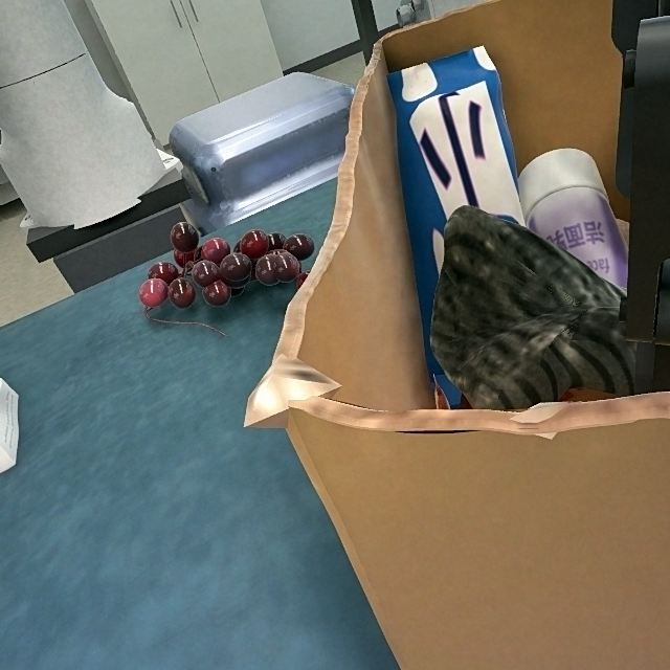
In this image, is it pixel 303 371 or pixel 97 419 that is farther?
pixel 97 419

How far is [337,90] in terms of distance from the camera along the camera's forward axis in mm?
693

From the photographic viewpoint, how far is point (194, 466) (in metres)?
0.307

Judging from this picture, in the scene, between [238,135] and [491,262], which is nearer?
[491,262]

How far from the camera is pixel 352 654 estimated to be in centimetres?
21.0

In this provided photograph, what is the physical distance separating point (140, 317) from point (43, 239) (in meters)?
0.225

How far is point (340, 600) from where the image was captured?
8.93 inches

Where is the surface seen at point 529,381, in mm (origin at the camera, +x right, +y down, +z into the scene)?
(58, 14, 175)

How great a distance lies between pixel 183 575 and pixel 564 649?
0.603 feet

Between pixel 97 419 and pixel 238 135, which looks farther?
pixel 238 135

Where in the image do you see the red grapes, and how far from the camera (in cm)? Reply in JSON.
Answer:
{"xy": [284, 265], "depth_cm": 37.4}

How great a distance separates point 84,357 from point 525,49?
346mm

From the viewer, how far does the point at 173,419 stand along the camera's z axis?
342mm

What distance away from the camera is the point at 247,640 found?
22.5cm

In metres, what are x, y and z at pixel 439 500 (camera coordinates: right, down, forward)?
(0.015, 0.025, 0.087)

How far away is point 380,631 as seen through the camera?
213 millimetres

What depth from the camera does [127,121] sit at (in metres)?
0.606

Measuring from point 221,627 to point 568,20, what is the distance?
286 mm
